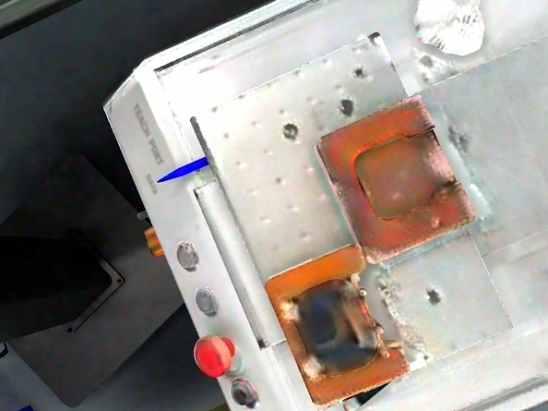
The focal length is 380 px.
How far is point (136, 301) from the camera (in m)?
0.97
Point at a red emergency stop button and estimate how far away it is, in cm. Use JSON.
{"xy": [218, 356], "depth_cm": 28.2}
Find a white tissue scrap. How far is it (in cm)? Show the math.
Location: (453, 8)
Edges: (413, 17), (481, 17)
Size in the image = 481 − 413 = 68 px
True size ≈ 4.7 cm
Distance = focal length × true size ÷ size in the image = 380 × 4.7 ÷ 68 = 26.3 cm
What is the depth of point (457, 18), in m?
0.27
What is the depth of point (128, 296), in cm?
97.1
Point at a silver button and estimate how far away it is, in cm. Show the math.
Location: (203, 293)
Edges: (199, 288), (211, 312)
Size in the image = √((211 − 199)² + (312 − 288)²) = 27 px
True size ≈ 2.2 cm
Distance = focal length × true size ÷ size in the image = 380 × 2.2 ÷ 27 = 31.0 cm
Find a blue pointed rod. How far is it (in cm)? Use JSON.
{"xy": [205, 162], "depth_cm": 28.1}
